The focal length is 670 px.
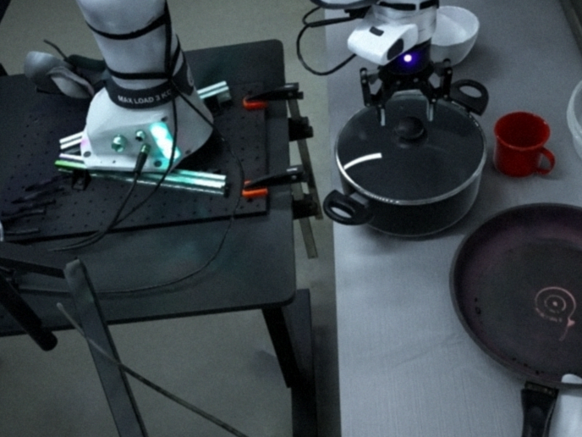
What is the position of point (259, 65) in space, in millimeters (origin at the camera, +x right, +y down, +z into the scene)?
(-61, -293, 1275)

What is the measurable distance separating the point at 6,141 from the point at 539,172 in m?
0.966

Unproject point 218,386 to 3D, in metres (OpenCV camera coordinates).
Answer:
(-0.216, 0.503, 2.002)

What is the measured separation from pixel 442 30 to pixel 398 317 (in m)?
0.685

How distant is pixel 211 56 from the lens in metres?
1.313

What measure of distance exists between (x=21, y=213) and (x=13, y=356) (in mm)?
1273

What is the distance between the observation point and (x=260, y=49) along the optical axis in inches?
51.36

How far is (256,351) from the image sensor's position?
2.058 metres

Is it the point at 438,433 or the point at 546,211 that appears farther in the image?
the point at 546,211

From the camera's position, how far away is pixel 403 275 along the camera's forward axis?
3.531ft

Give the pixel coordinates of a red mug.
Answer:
(531, 136)

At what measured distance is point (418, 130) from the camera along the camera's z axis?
41.53 inches

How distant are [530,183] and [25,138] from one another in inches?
35.79

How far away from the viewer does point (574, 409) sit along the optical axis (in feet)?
2.889

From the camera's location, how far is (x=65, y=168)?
1.135 metres

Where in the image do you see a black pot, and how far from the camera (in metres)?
(405, 218), 1.062 metres

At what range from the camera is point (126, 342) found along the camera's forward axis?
84.37 inches

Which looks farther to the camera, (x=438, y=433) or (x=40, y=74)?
(x=40, y=74)
